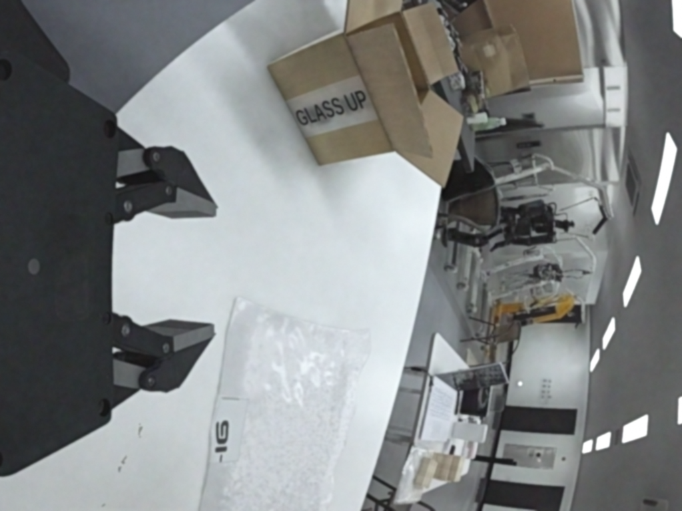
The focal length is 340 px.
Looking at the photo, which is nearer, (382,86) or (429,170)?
(382,86)

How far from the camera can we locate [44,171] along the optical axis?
0.048 metres

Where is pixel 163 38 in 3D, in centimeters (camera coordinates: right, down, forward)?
(-65.0, -79.7, 95.8)

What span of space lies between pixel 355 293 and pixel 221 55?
1.132ft

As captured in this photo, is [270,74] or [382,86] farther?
[270,74]

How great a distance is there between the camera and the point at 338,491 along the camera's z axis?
16.88 inches

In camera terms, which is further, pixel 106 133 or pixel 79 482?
pixel 79 482

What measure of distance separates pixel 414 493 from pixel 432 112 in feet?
3.587

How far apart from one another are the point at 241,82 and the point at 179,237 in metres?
0.170

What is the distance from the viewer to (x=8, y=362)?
0.039 m

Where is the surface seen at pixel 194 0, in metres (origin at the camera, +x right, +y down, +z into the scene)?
(-0.603, -1.054, 1.043)

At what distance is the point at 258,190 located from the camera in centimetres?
32.7

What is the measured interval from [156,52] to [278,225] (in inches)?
42.76

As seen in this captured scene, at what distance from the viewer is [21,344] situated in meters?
0.042

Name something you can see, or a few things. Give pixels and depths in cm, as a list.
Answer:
- light grey box (465, 434): 129.4 cm
- clear bubble wrap (270, 424): 32.2 cm
- laptop (438, 419): 111.6 cm
- brown cardboard box (382, 90): 29.0 cm

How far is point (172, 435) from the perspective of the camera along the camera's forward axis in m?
0.232

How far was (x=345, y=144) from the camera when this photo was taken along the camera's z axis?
1.215 ft

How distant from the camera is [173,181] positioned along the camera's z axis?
0.390 feet
